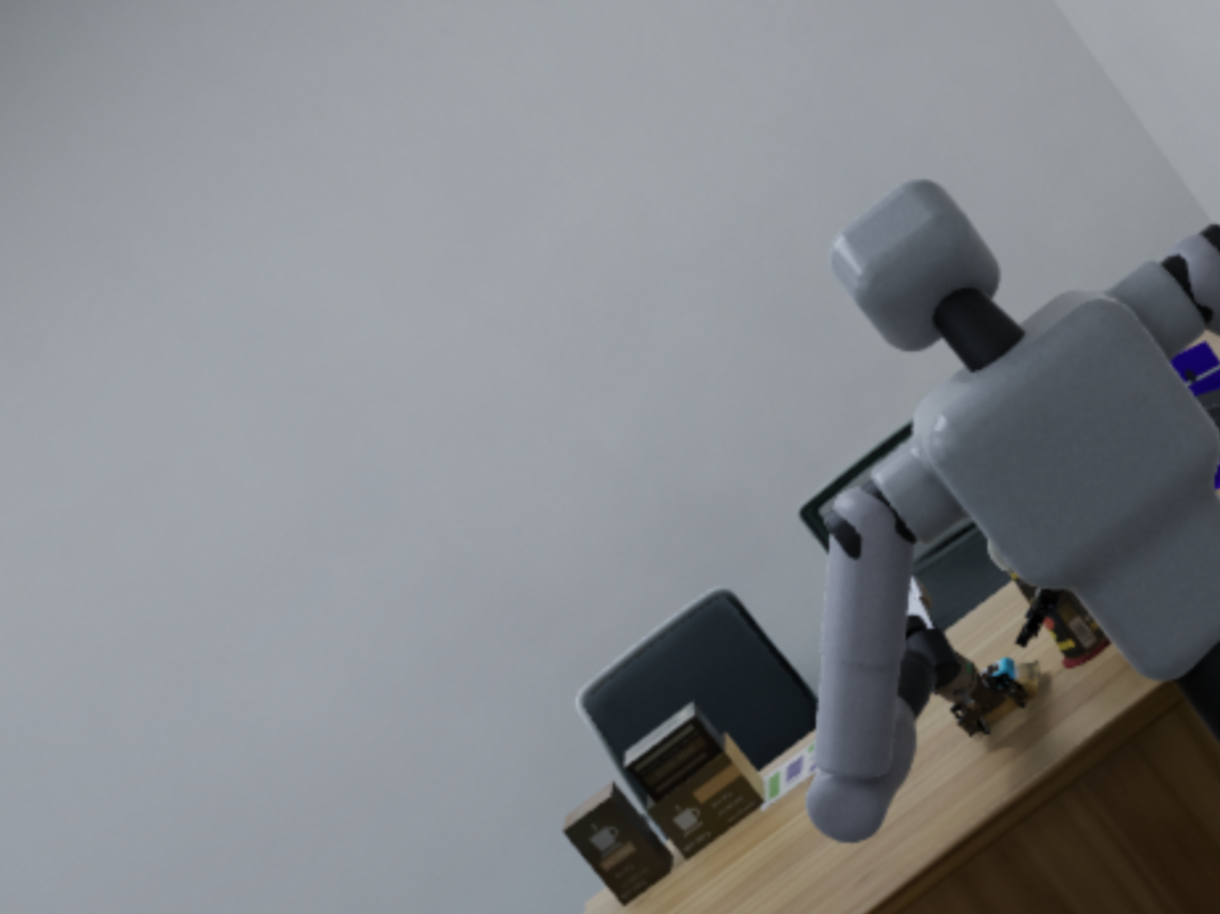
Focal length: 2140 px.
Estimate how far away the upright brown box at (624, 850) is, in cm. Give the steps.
Physical size ≈ 15.8 cm
Endpoints: (585, 803), (652, 885)
Size in pixels = √((652 − 585)² + (885 − 803)²) = 106 px
Depth = focal length × physical size ÷ size in pixels = 2140 × 15.8 ÷ 106 = 319.0 cm
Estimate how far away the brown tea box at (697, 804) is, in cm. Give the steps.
Physical size ≈ 16.2 cm
Endpoints: (664, 831), (750, 763)
Size in pixels = √((750 − 664)² + (831 − 763)²) = 110 px
Depth = focal length × physical size ÷ size in pixels = 2140 × 16.2 ÷ 110 = 315.2 cm
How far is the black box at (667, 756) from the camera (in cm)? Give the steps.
Physical size ≈ 13.9 cm
Endpoints: (636, 780), (712, 723)
Size in pixels = √((712 − 636)² + (780 − 723)²) = 95 px
Depth = focal length × physical size ÷ size in pixels = 2140 × 13.9 ÷ 95 = 313.1 cm
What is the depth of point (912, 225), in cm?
221.8
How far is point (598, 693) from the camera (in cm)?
425.5
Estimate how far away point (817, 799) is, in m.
2.290
